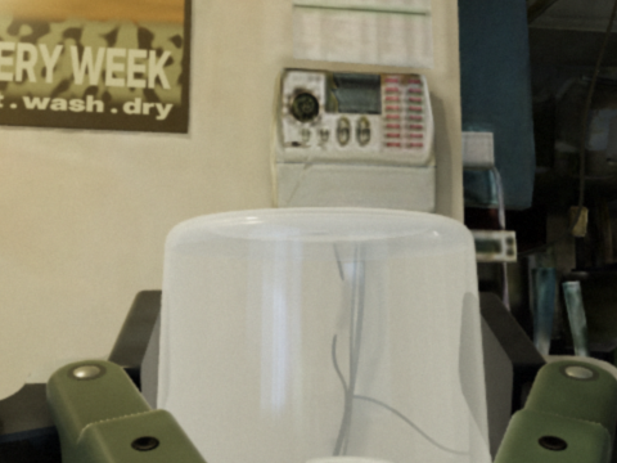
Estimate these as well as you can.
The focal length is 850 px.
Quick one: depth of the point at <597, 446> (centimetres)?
I'd estimate 10.2 cm.
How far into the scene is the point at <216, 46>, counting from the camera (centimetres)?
Around 96.4 cm.
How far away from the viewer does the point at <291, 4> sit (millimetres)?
The depth is 988 mm.
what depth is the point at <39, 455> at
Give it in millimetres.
Around 121 mm.
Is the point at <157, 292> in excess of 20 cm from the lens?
no
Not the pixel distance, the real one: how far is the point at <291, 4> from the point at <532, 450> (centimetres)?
roughly 93.5 cm
